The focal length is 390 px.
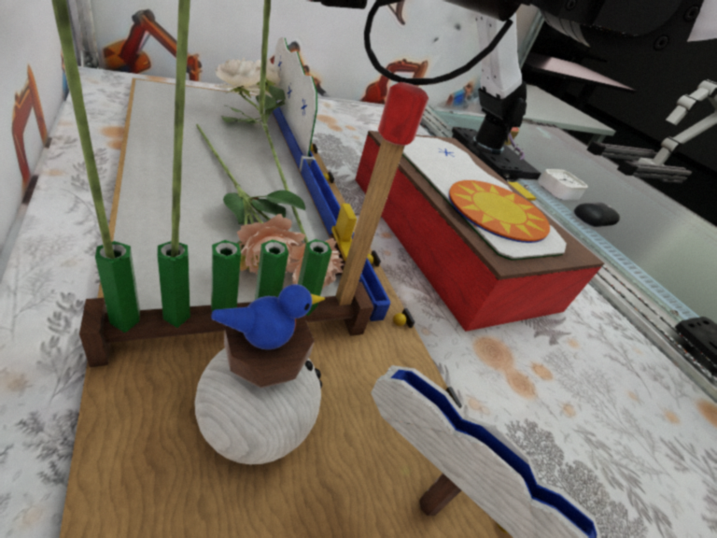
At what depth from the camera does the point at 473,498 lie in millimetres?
234

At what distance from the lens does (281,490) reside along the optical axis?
26.3cm

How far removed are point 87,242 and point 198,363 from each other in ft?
0.658

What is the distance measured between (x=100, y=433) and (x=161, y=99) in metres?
0.598

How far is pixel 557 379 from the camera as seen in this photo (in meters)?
0.423

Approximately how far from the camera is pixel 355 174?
2.204 feet

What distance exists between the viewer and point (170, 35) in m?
0.805

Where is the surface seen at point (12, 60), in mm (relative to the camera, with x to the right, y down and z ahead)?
(-395, -238, 447)

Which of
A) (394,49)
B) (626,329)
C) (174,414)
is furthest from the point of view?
(394,49)

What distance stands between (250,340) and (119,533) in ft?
0.456

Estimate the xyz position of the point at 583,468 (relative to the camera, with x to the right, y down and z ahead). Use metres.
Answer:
(0.200, 0.177, 0.348)

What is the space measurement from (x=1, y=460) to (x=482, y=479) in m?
0.297

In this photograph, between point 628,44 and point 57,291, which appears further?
point 57,291

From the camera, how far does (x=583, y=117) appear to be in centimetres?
153.1

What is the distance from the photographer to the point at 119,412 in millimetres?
274

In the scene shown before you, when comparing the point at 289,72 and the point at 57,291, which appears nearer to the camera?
the point at 57,291

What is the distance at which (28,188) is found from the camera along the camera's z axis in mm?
466
